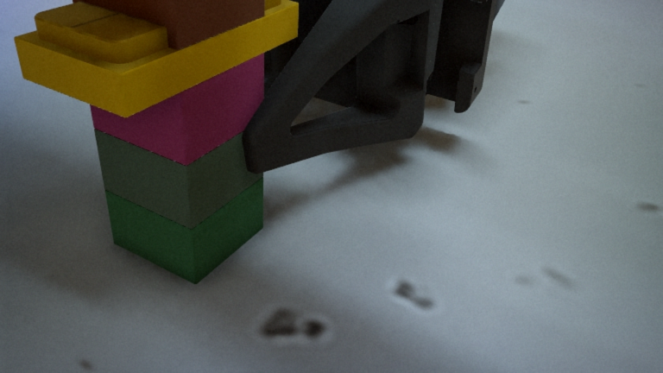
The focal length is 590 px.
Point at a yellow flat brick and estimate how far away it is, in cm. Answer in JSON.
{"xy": [134, 65], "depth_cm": 11.8}
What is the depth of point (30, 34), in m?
0.128
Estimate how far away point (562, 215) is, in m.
0.201
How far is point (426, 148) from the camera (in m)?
0.235
